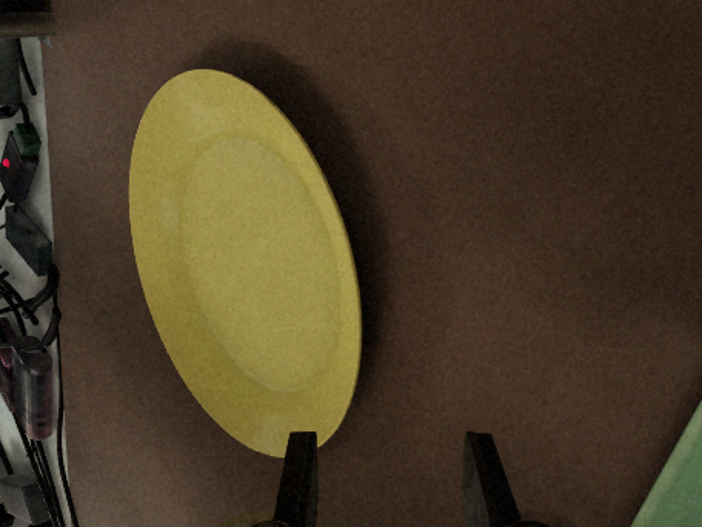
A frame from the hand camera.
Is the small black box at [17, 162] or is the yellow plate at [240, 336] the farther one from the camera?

small black box

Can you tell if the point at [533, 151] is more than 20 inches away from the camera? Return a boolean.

False

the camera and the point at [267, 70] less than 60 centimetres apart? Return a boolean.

True

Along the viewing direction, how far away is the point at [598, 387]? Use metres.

0.210

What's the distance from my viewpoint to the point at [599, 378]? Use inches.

8.2

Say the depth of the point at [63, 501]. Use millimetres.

742

